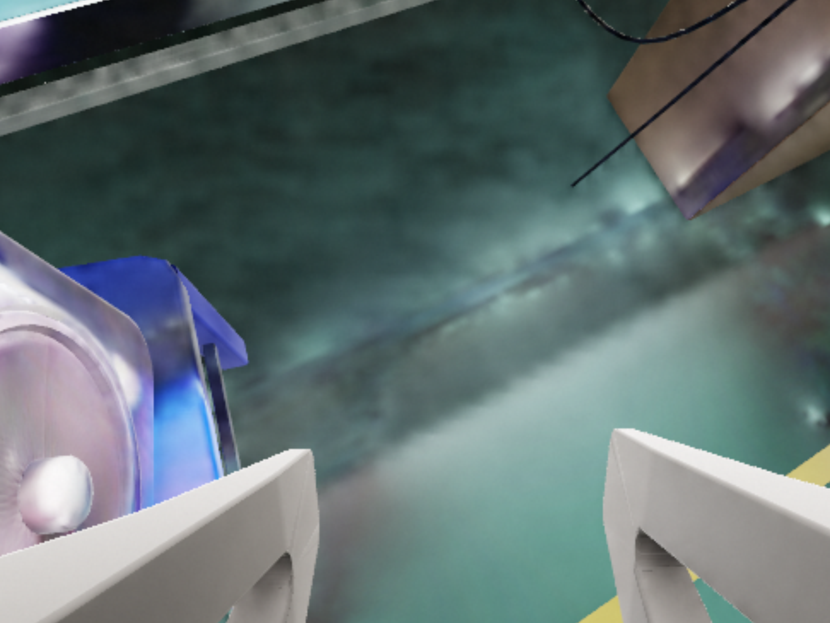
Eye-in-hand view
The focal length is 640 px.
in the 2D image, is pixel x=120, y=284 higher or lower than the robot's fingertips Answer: higher
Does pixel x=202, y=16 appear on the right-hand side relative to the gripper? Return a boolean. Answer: false
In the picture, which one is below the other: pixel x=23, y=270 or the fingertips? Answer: the fingertips
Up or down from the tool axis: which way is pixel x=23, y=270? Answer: down
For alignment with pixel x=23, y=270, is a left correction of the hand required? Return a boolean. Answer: true
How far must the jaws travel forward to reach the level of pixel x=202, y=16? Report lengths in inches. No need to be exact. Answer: 10 in
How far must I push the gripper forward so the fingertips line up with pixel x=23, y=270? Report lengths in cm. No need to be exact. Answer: 28 cm
